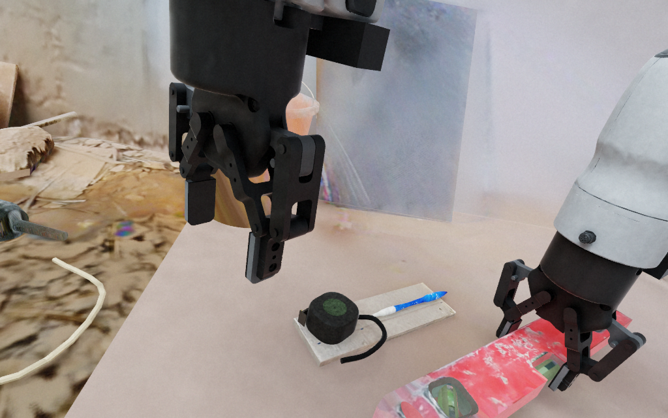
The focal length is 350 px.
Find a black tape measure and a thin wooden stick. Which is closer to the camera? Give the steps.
Black tape measure: pixel (336, 322), depth ≈ 40.4 cm
Thin wooden stick: pixel (40, 124), depth ≈ 70.5 cm
Comparison: 40.4 < 70.5
Answer: black tape measure
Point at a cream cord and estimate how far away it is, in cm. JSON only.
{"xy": [75, 337], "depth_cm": 34.9}
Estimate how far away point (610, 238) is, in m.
0.297
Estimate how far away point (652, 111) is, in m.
0.267
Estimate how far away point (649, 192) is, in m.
0.278
